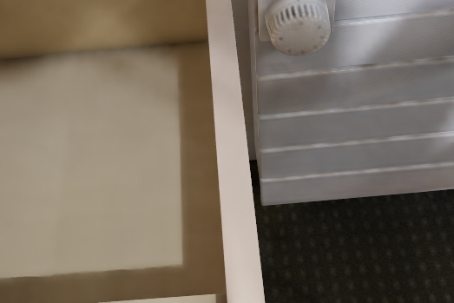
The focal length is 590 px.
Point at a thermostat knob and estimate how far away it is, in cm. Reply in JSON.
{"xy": [309, 19], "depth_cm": 57.0}
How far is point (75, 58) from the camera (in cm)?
62.8
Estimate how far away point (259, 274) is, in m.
0.333
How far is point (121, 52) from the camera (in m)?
0.628
